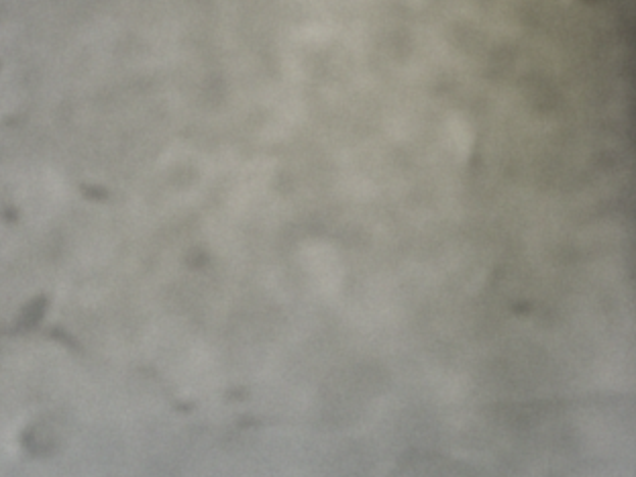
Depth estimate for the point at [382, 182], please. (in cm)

approximately 21.8 cm

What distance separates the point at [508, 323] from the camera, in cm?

approximately 21.4 cm

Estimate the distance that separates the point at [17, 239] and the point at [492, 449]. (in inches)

approximately 2.7 in

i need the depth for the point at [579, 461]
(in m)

approximately 0.211 m

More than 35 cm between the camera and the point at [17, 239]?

nope

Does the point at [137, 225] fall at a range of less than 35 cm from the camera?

yep

